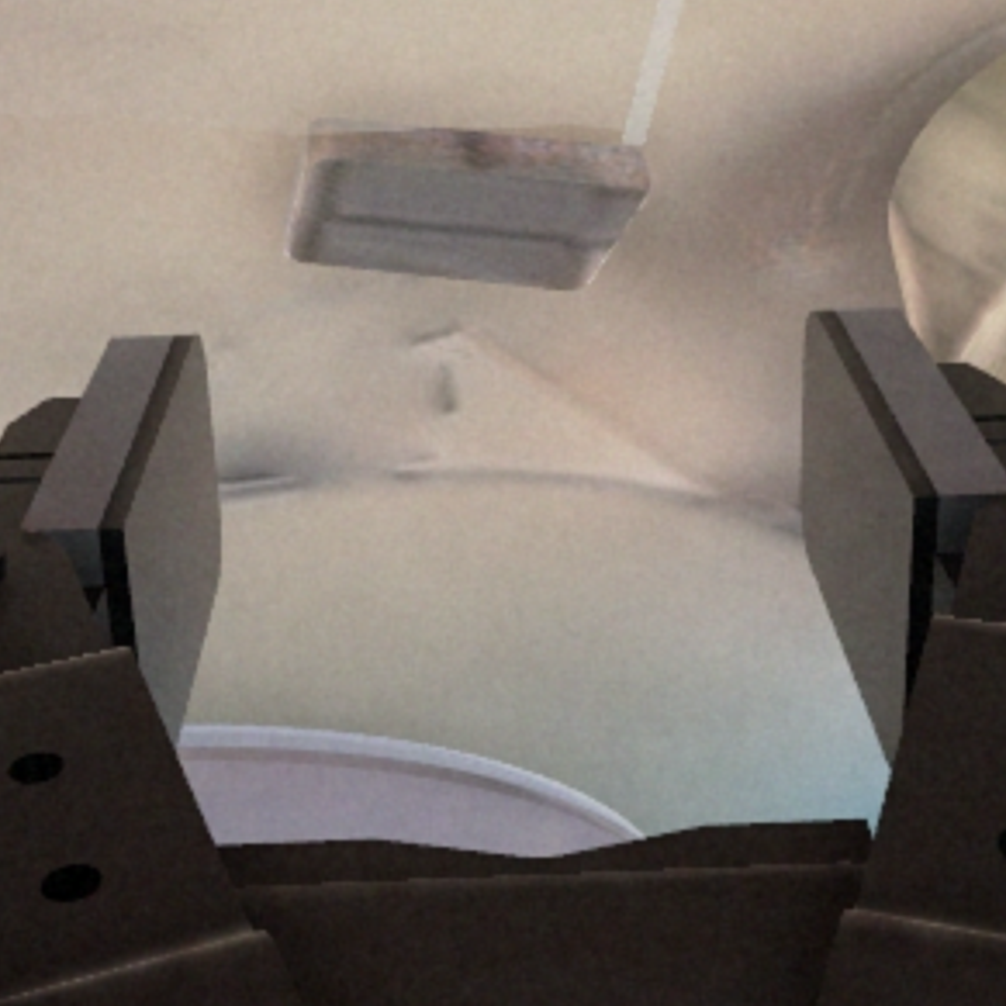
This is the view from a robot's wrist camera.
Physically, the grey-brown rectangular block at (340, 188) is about 3.3 centimetres in length.
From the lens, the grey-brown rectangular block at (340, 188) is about 18.4 centimetres away.
